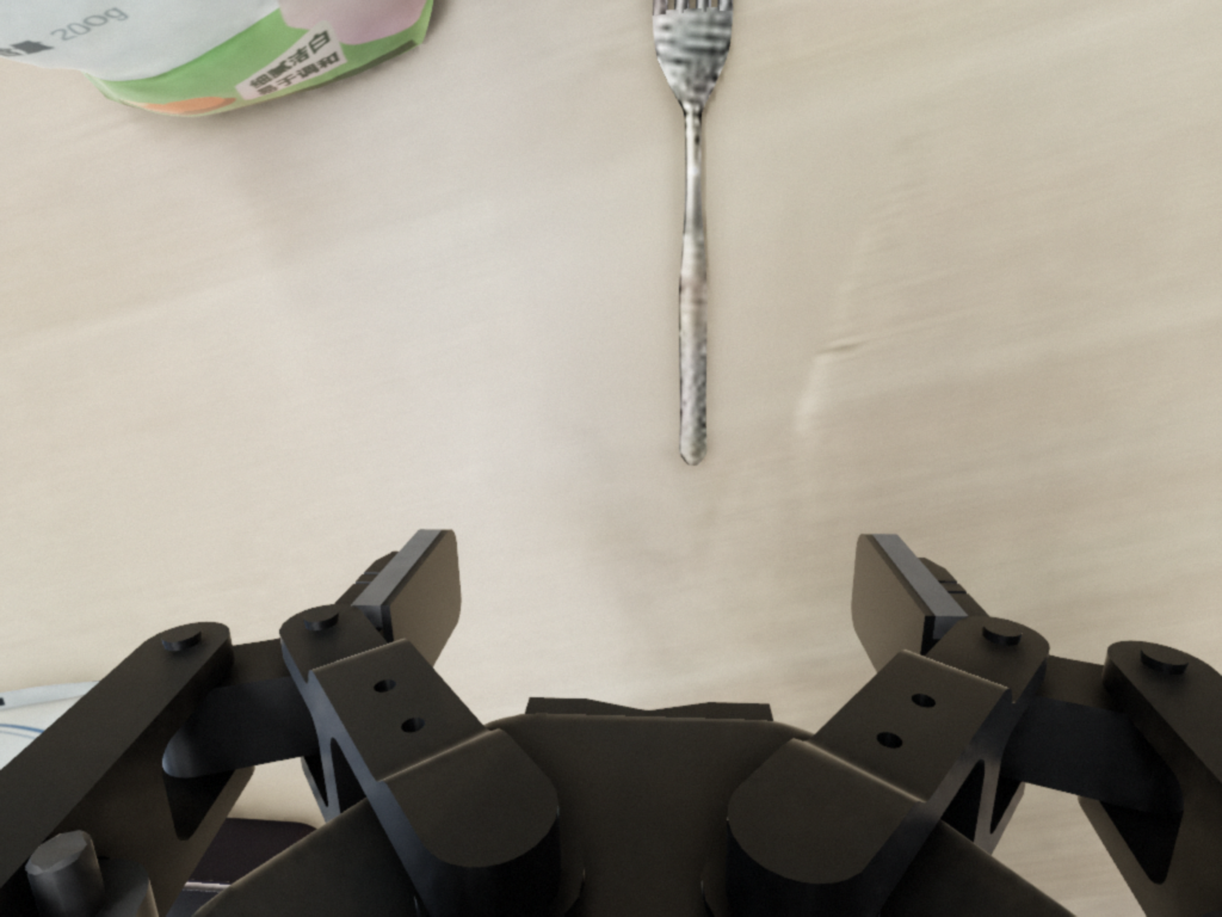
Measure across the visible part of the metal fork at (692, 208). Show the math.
True size ≈ 14.0 cm
Edges: (692, 8), (692, 465)
Apparent size = 465 - 8 = 457 px
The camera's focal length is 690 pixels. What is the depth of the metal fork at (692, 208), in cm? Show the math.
Depth = focal length * true size / apparent size = 690 * 14.0 / 457 = 21.1 cm
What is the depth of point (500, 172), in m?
0.221
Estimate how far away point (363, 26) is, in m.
0.196
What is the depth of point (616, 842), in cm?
6.6
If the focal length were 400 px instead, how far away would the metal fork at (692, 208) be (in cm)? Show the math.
Depth = focal length * true size / apparent size = 400 * 14.0 / 457 = 12.3 cm
